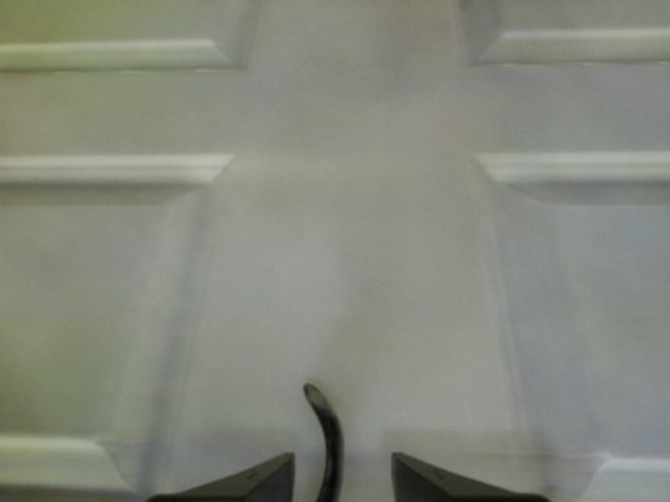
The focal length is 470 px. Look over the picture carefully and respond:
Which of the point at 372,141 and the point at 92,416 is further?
the point at 372,141

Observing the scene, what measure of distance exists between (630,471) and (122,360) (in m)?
0.28

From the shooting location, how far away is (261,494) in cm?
13.8

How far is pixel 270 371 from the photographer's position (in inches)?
10.43

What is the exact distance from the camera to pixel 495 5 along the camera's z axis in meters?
0.44

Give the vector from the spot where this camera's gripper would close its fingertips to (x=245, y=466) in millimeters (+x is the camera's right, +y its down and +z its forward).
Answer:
(-49, 23, 46)

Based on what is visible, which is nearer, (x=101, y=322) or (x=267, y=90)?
(x=101, y=322)

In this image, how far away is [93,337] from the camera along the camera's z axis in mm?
282

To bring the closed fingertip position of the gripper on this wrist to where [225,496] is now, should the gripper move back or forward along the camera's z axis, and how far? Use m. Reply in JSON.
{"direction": "back", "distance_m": 0.070}

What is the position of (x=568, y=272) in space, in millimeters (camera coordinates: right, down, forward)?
(143, 13, 288)

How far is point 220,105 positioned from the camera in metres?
0.39

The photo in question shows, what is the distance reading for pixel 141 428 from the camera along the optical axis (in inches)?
10.23

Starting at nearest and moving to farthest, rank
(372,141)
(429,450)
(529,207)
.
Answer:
(429,450), (529,207), (372,141)

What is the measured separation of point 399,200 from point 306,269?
0.269ft

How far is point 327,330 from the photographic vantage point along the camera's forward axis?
0.906 ft

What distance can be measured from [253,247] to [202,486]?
0.19m

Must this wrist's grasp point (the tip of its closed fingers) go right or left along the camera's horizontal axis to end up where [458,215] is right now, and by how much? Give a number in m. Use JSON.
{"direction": "right", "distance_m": 0.079}

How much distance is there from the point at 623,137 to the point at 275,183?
0.26 metres

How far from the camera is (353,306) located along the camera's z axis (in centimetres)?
28.3

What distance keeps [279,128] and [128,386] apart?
0.21 metres

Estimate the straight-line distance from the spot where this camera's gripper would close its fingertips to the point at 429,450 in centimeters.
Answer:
6.5

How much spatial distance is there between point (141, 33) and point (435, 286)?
1.215 feet

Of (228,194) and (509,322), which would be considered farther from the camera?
(228,194)

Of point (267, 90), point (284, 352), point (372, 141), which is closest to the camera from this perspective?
point (284, 352)

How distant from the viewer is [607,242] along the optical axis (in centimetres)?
29.8

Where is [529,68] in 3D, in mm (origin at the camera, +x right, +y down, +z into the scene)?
(161, -152, 390)

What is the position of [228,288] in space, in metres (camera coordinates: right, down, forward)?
(-0.067, 0.023, 0.294)
